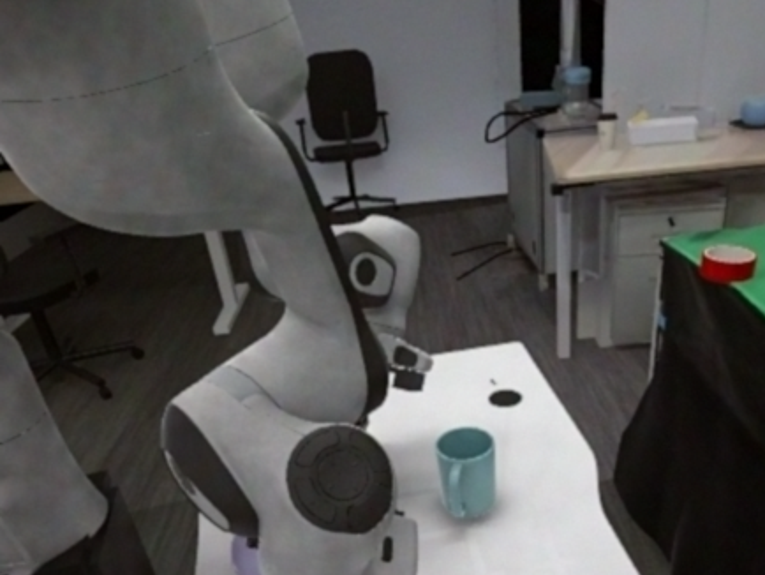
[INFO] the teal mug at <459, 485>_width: 7.1 cm.
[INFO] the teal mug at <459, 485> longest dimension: 11.7 cm.
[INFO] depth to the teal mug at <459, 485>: 80.1 cm.
